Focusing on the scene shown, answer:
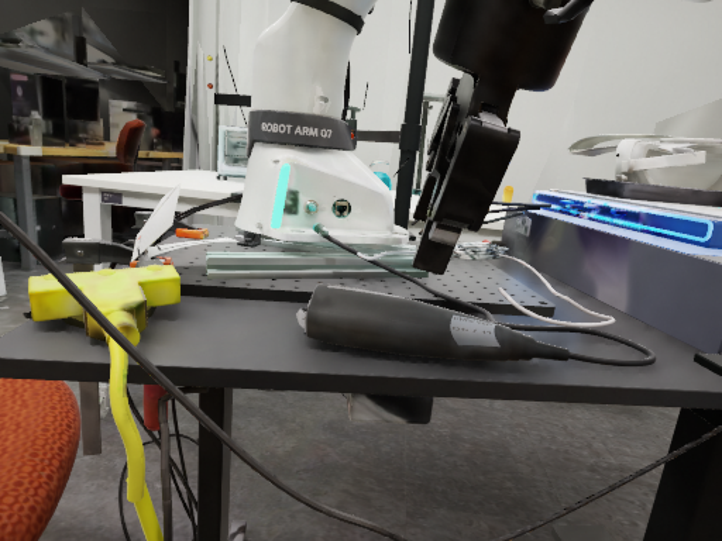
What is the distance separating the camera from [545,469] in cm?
150.5

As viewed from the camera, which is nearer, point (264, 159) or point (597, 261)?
point (264, 159)

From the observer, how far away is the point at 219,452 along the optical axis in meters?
0.64

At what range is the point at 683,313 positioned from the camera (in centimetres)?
48.3

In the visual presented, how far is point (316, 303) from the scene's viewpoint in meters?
0.38

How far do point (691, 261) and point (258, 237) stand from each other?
0.53m

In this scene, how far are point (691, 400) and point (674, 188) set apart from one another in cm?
49.0

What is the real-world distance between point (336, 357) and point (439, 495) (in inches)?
45.45

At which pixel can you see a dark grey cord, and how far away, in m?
(164, 457), 0.327 m

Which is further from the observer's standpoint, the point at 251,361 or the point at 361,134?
the point at 361,134

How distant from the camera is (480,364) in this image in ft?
1.26

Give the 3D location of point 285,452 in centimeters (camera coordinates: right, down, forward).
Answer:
(-23.5, 56.9, 146.4)

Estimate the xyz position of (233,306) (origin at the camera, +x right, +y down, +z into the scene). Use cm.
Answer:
(-12.6, 3.5, 46.3)

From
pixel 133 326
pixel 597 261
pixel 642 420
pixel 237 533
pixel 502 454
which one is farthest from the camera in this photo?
pixel 642 420

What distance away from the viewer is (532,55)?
0.24 m

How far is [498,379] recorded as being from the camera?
14.16 inches

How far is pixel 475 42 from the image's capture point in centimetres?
24.2

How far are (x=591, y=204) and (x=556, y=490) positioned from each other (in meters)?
1.07
